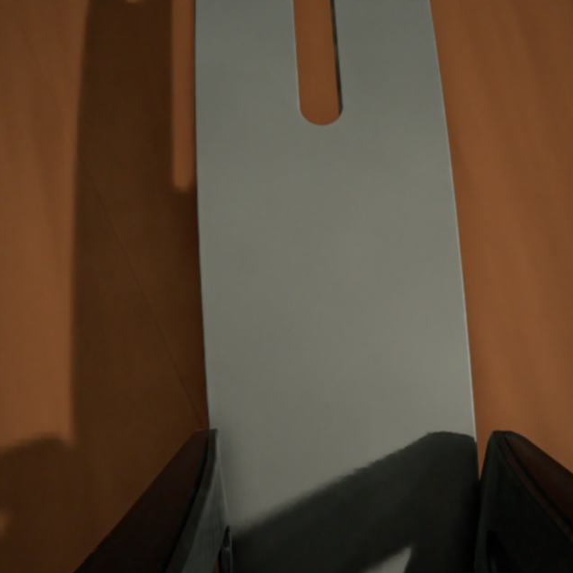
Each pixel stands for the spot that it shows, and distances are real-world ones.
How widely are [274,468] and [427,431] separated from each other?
0.86 inches

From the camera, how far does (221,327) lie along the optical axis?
0.09m

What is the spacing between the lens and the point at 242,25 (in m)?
0.11

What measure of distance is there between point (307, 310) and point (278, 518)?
0.03m

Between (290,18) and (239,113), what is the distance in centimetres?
1.9

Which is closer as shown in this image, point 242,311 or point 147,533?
point 147,533

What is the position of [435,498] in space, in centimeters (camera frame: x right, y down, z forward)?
(2.0, 2.9, 9.0)

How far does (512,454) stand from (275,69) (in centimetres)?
6.7

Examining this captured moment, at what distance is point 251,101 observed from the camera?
0.338 ft

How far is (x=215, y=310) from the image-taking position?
9.5cm

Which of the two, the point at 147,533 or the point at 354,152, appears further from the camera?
the point at 354,152

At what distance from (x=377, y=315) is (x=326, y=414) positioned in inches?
0.63

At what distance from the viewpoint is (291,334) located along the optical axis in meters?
0.09

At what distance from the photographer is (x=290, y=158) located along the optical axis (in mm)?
101

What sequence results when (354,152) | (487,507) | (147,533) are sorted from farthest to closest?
1. (354,152)
2. (487,507)
3. (147,533)

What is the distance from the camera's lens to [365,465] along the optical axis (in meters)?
0.09

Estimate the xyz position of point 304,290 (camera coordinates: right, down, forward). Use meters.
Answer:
(0.003, 0.001, 0.096)

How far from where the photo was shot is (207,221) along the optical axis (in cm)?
9.8

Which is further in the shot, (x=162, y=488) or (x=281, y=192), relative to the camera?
(x=281, y=192)

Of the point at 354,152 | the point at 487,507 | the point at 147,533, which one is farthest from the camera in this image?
the point at 354,152

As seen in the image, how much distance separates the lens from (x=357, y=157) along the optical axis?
0.10 metres

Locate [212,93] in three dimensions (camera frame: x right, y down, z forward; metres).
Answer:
(-0.011, -0.030, 0.103)

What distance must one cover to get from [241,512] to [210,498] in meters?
0.02
